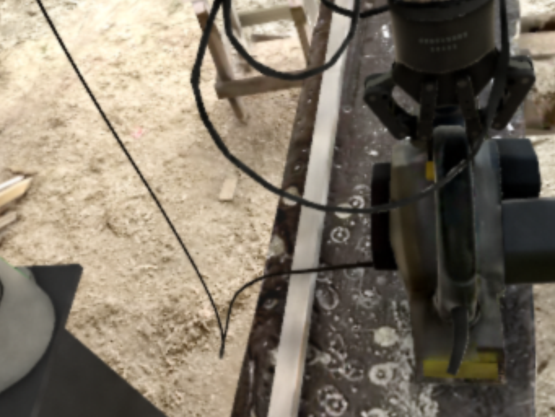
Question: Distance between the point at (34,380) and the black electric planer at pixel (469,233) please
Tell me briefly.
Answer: Somewhere around 50 centimeters.

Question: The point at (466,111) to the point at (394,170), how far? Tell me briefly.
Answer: Somewhere around 11 centimeters.

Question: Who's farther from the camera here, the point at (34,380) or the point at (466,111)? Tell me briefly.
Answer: The point at (34,380), I'd say.

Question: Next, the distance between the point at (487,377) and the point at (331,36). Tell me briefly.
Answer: Around 55 centimeters.

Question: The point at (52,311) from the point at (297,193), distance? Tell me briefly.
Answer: That's roughly 33 centimeters.

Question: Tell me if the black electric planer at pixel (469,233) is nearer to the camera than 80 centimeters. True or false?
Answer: True

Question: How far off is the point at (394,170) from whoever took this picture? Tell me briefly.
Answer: Around 62 centimeters.

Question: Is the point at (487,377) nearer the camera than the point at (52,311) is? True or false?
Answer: True

